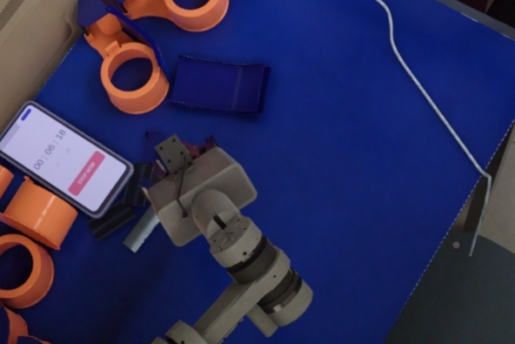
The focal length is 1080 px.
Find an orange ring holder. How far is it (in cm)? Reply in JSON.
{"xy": [29, 202], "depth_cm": 124.4}
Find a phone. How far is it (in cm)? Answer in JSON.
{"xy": [95, 178], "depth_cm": 131.4}
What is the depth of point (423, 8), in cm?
134.8
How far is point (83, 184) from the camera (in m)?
1.314
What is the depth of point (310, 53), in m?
1.347
